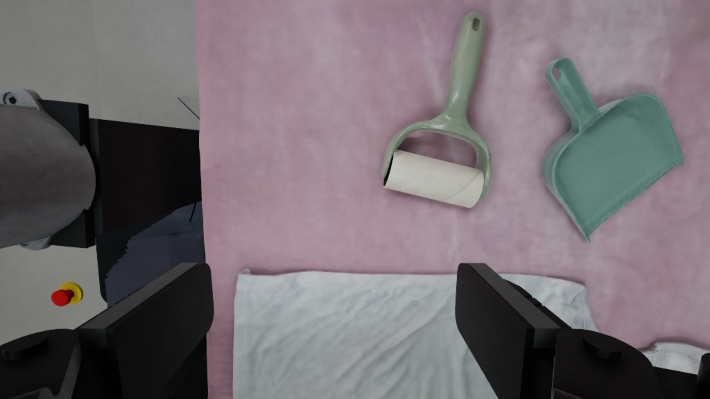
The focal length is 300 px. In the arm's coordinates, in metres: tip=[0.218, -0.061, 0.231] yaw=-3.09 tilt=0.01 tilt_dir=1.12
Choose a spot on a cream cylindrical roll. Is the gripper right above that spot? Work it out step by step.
Cream cylindrical roll: pixel (428, 178)
Spot straight below the gripper: (350, 186)
Offset right in the image ≈ 0.082 m
Offset up in the image ≈ 0.013 m
Image right, in the arm's axes = (cos(yaw), sin(yaw)) = (cos(-3.09), sin(-3.09)) = (-0.999, -0.052)
Image up, in the arm's axes = (-sin(yaw), cos(yaw)) = (0.052, -0.999)
Move = offset right × image right + offset up × image up = 0.082 × (-0.999, -0.052) + 0.013 × (0.052, -0.999) = (-0.081, -0.017) m
Target = tip + move = (0.218, -0.061) + (-0.081, -0.017) = (0.137, -0.078) m
Length of the move = √((-0.081)² + (-0.017)²) = 0.083 m
Lined up (within 0.02 m)? 0.083 ≥ 0.02, so no
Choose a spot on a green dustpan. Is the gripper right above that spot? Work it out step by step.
Green dustpan: pixel (616, 152)
Spot straight below the gripper: (350, 186)
Offset right in the image ≈ 0.309 m
Offset up in the image ≈ 0.039 m
Image right, in the arm's axes = (cos(yaw), sin(yaw)) = (cos(-3.09), sin(-3.09)) = (-0.999, -0.052)
Image up, in the arm's axes = (-sin(yaw), cos(yaw)) = (0.052, -0.999)
Move = offset right × image right + offset up × image up = 0.309 × (-0.999, -0.052) + 0.039 × (0.052, -0.999) = (-0.307, -0.055) m
Target = tip + move = (0.218, -0.061) + (-0.307, -0.055) = (-0.089, -0.116) m
Length of the move = √((-0.307)² + (-0.055)²) = 0.312 m
Lined up (within 0.02 m)? 0.312 ≥ 0.02, so no
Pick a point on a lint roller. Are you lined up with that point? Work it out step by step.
Lint roller: pixel (458, 125)
Spot straight below the gripper: (350, 186)
Offset right in the image ≈ 0.112 m
Offset up in the image ≈ 0.067 m
Image right, in the arm's axes = (cos(yaw), sin(yaw)) = (cos(-3.09), sin(-3.09)) = (-0.999, -0.052)
Image up, in the arm's axes = (-sin(yaw), cos(yaw)) = (0.052, -0.999)
Move = offset right × image right + offset up × image up = 0.112 × (-0.999, -0.052) + 0.067 × (0.052, -0.999) = (-0.108, -0.073) m
Target = tip + move = (0.218, -0.061) + (-0.108, -0.073) = (0.110, -0.134) m
Length of the move = √((-0.108)² + (-0.073)²) = 0.130 m
Lined up (within 0.02 m)? 0.130 ≥ 0.02, so no
